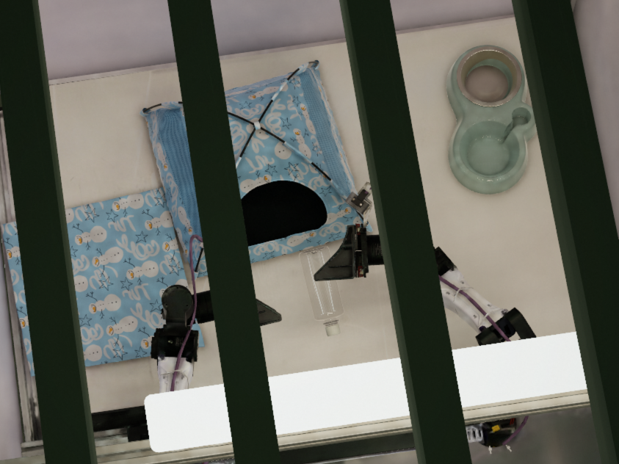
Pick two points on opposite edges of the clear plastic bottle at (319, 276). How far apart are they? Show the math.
Actual size ~ 14.8 cm
Edge pixels: (313, 249), (331, 325)
Size in the image = sqrt((331 - 313)**2 + (325 - 249)**2) = 78 px
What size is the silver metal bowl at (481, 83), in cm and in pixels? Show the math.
Actual size ~ 13.2 cm
Edge pixels: (456, 76), (521, 76)
Size in the image = 521 - 456 = 65 px
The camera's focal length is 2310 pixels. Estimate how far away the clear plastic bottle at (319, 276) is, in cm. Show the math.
Distance from the camera = focal length * actual size / size in the image = 2310 * 14.8 / 78 = 438.3 cm
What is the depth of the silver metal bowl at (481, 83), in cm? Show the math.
Distance from the camera = focal length * actual size / size in the image = 2310 * 13.2 / 65 = 469.1 cm
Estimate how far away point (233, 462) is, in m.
4.540
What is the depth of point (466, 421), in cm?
355.6
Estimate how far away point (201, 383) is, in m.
4.588
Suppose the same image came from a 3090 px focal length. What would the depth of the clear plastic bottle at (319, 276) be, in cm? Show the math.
Distance from the camera = focal length * actual size / size in the image = 3090 * 14.8 / 78 = 586.3 cm
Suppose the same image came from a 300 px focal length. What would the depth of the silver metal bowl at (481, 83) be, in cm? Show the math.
Distance from the camera = focal length * actual size / size in the image = 300 * 13.2 / 65 = 60.9 cm
